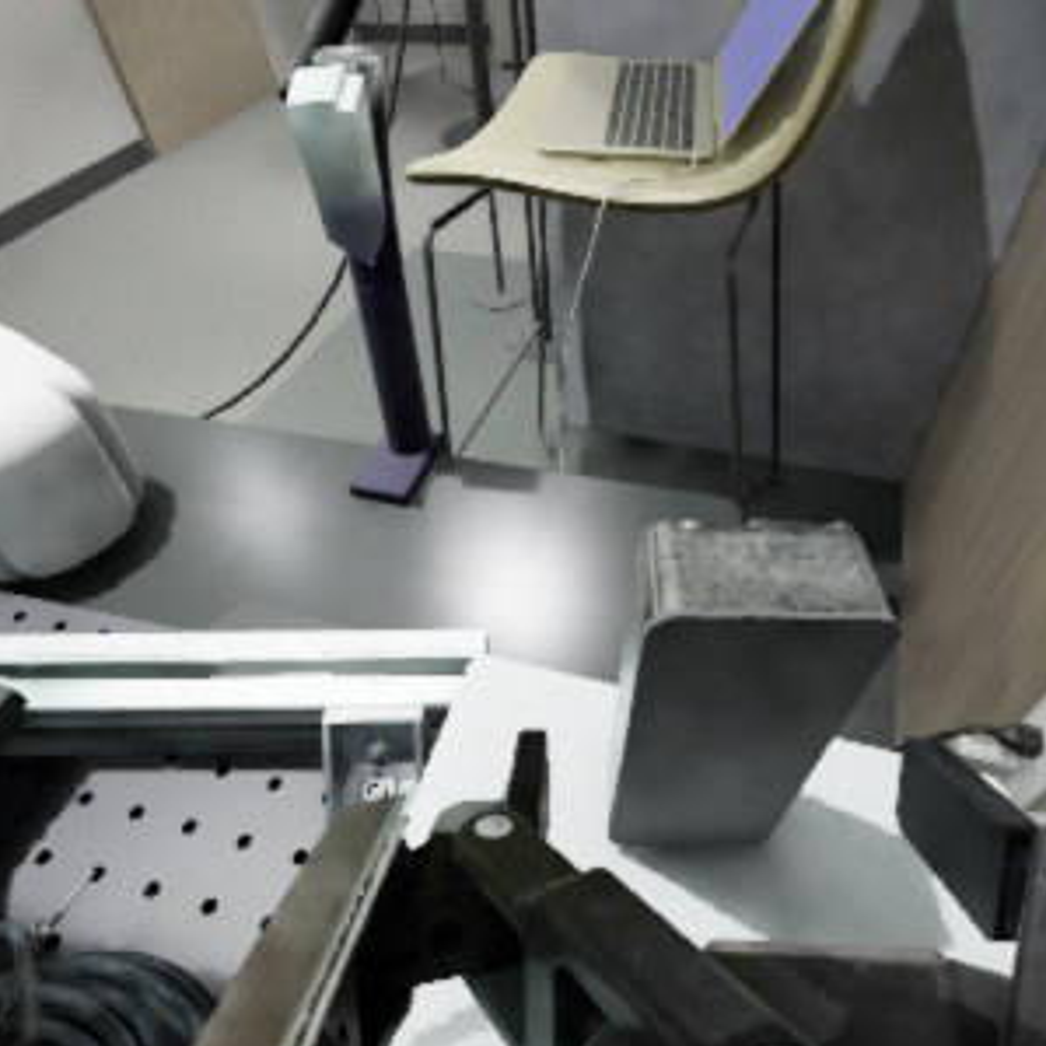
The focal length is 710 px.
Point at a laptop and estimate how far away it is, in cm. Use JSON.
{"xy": [641, 103], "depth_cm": 91.1}
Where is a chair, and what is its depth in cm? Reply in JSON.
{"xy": [509, 169], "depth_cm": 77.0}
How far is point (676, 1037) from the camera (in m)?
0.069
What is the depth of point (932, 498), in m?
1.204
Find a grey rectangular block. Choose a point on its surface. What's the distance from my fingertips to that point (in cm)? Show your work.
Where the fingertips would meet: pixel (714, 750), depth ~ 16.6 cm
Grey rectangular block: pixel (788, 673), depth ~ 15.5 cm
Forward = object depth - fingertip depth = 15.5 - 16.6 = -1.1 cm
Right of the fingertips ~ 1.4 cm
Down from the fingertips ~ -1.9 cm
Straight-line distance = sqrt(forward**2 + right**2 + down**2) = sqrt((-1.1)**2 + 1.4**2 + (-1.9)**2) = 2.6 cm
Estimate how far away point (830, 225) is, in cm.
115.1
